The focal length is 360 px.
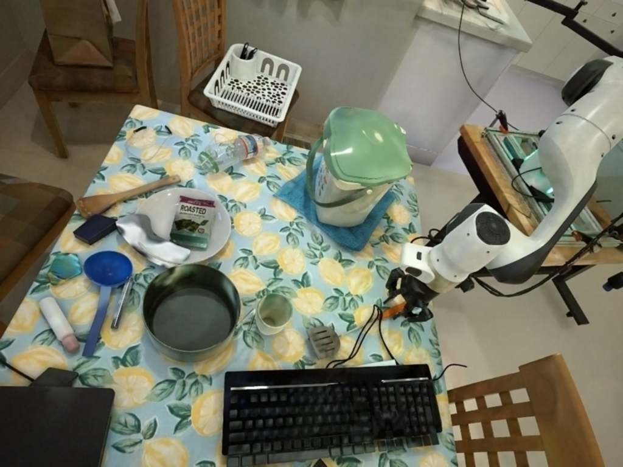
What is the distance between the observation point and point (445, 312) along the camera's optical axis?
6.168ft

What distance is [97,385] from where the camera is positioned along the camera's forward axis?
651 millimetres

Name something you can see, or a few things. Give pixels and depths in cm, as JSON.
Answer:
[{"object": "blue towel", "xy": [355, 236], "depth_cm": 101.2}, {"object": "cream bin", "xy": [356, 168], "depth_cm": 82.8}, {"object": "kitchen utensil", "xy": [329, 332], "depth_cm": 82.2}, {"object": "chair", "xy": [128, 88], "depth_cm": 155.7}, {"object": "dark pan", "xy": [176, 325], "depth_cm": 74.5}, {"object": "black keyboard", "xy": [294, 399], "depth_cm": 69.8}]

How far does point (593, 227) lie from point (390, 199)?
2.209 ft

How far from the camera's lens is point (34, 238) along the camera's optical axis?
1072 mm

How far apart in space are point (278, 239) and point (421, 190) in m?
1.681

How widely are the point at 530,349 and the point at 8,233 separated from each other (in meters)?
2.292

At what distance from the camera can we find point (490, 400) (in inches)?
65.85

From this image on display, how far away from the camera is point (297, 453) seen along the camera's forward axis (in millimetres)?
655

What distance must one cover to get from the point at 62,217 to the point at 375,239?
39.87 inches

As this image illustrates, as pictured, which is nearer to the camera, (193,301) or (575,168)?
(575,168)

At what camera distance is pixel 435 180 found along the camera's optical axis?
97.53 inches

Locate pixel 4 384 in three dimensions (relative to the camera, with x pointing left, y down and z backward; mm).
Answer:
(526, 259, -615)

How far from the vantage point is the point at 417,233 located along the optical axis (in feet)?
3.587

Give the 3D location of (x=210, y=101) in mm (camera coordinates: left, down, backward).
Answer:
(456, -593, -1616)

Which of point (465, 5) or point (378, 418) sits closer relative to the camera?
point (378, 418)

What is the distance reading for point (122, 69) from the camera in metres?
1.582

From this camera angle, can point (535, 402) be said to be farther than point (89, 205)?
No
